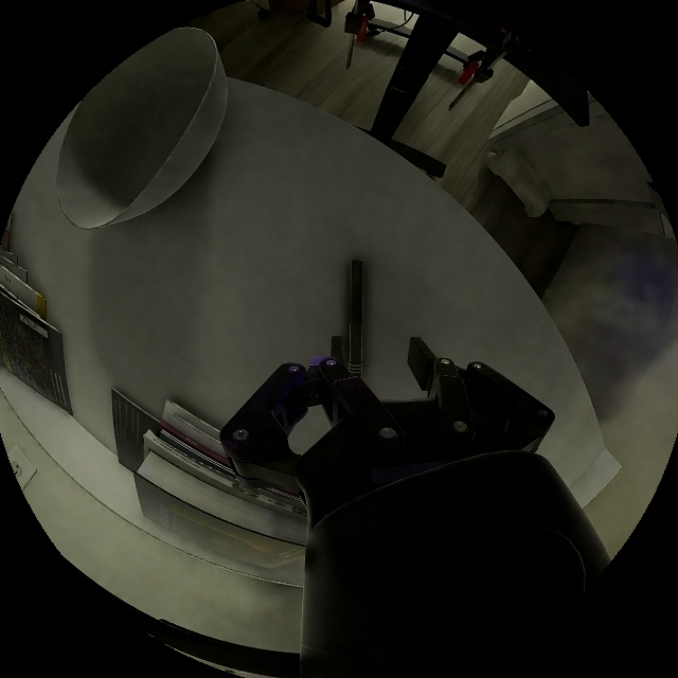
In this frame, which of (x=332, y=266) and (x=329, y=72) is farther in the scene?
(x=329, y=72)

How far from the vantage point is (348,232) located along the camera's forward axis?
0.556ft

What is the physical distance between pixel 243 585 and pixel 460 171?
1.529 meters

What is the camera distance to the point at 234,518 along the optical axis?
0.661ft

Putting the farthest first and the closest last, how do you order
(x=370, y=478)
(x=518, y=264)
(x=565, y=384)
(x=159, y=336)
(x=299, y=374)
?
(x=518, y=264) > (x=565, y=384) > (x=159, y=336) > (x=299, y=374) > (x=370, y=478)

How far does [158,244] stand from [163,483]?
24.5 cm

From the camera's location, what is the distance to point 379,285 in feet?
0.610

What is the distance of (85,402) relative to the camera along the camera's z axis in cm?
23.1

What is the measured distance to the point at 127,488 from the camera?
0.820 feet

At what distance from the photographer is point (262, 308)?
7.48 inches

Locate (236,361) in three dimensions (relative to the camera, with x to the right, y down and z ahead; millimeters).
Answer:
(-94, 21, 208)

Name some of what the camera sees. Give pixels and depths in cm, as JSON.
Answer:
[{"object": "thick book", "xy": [226, 521], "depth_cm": 19.0}, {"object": "black pen", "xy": [358, 295], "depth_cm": 17.8}, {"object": "white bowl", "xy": [141, 170], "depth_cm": 12.8}, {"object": "thin magazine", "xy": [279, 498], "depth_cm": 23.5}, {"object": "thin book", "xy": [165, 449], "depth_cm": 19.9}]

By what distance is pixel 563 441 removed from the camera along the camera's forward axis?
0.993 feet

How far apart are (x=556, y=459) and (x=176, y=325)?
0.698 m

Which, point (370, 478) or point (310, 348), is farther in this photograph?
point (310, 348)

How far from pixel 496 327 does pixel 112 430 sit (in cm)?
54.9

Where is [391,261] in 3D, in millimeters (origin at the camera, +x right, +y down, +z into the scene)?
(41, -60, 179)

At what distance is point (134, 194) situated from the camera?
0.133 meters
